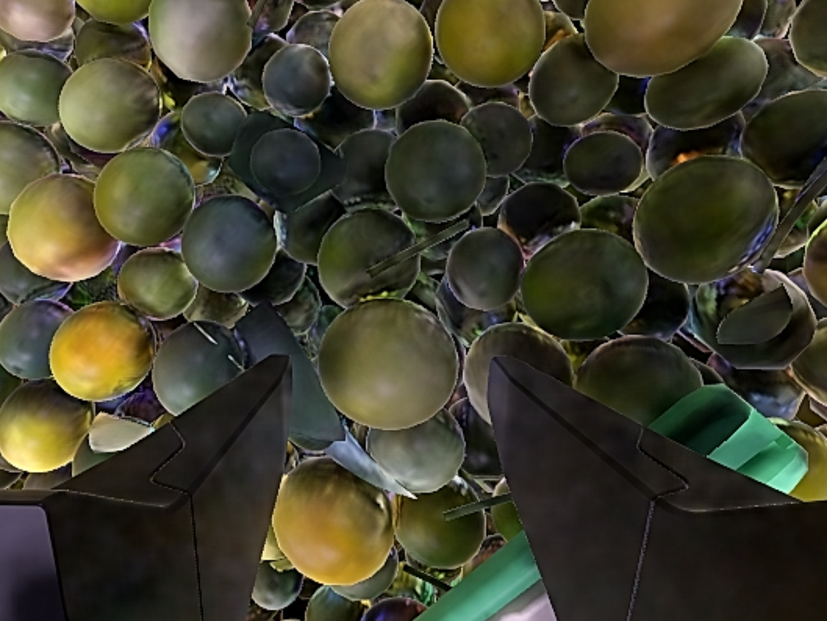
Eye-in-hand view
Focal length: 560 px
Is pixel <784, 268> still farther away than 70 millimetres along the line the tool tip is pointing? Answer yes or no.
no

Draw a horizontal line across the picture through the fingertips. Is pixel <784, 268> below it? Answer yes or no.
No.

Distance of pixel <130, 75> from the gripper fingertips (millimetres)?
It's 84 millimetres.

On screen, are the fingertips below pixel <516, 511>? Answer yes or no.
No.

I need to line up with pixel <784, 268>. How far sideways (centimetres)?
That's 9.7 centimetres to the right.

